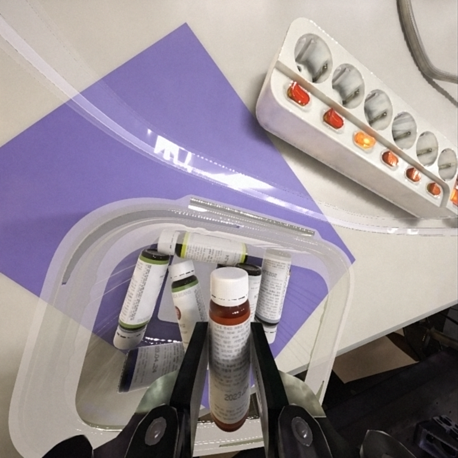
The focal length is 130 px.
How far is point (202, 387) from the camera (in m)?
0.061
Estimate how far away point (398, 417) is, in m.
0.182
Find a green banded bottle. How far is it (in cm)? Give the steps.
Location: (129, 326)
Edge pixels: (126, 295), (155, 304)
Span in pixels = √((155 - 126)² + (304 - 295)²) = 30 px
True span ≈ 2.4 cm
Depth = focal length · true span / span in pixels = 130 · 2.4 / 30 = 10.4 cm
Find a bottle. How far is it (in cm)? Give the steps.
Location: (225, 343)
Edge pixels: (208, 365), (250, 365)
Span in pixels = 250 - 208 = 42 px
True span ≈ 2.2 cm
Depth = focal length · true span / span in pixels = 130 · 2.2 / 42 = 6.8 cm
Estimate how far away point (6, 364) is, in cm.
11.0
